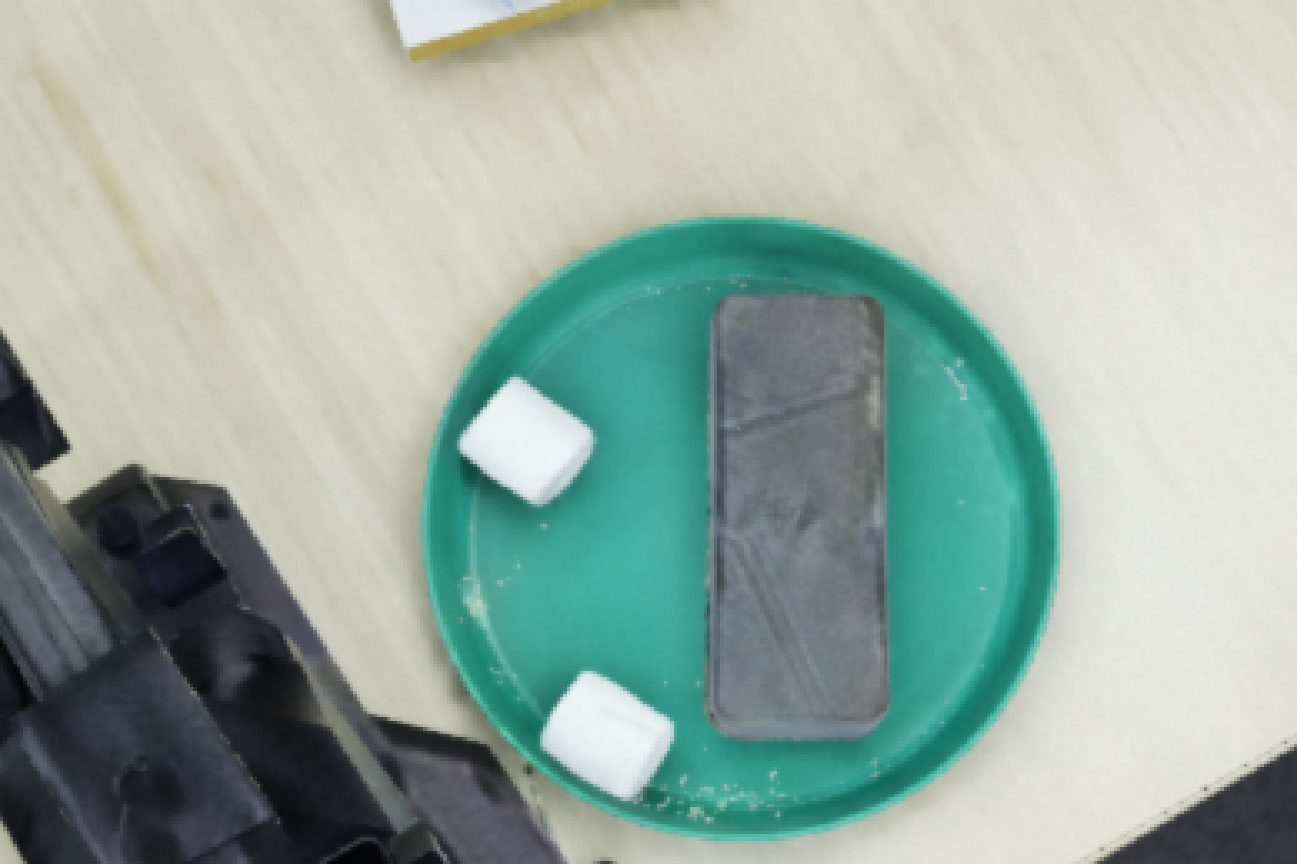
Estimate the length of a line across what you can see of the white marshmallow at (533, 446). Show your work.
Physical size ≈ 3.4 cm
Edges: (480, 410), (576, 476)
Size in the image = √((576 - 480)² + (476 - 410)²) = 116 px
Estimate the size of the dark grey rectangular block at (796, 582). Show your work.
Physical size ≈ 12.8 cm
Edges: (796, 293), (796, 739)
Size in the image = 739 - 293 = 446 px
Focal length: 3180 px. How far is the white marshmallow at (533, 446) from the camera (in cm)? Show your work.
Distance = focal length × physical size / size in the image = 3180 × 3.4 / 116 = 93.2 cm
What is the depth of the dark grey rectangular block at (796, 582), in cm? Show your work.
Distance = focal length × physical size / size in the image = 3180 × 12.8 / 446 = 91.3 cm
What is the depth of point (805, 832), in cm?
90.3
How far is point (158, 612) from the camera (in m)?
0.901
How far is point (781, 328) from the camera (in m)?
0.913
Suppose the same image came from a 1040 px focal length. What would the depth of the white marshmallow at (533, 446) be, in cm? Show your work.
Distance = focal length × physical size / size in the image = 1040 × 3.4 / 116 = 30.5 cm
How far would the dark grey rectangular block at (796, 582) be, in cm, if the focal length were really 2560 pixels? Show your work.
Distance = focal length × physical size / size in the image = 2560 × 12.8 / 446 = 73.5 cm
